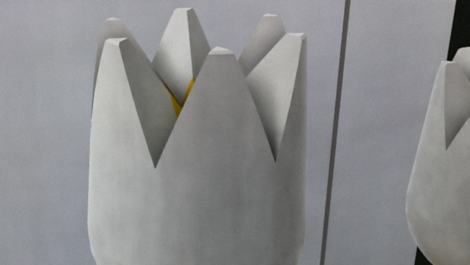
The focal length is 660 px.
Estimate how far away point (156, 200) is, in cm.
7.4
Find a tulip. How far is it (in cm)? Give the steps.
Pixel: (201, 253)
Edge pixels: (89, 176), (306, 178)
Size in the image = √((306 - 89)² + (178 - 176)²) = 217 px
True size ≈ 2.6 cm
Distance from the camera = focal length · true size / size in the image = 660 · 2.6 / 217 = 7.9 cm
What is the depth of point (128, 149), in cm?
7.4
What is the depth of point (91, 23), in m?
0.33
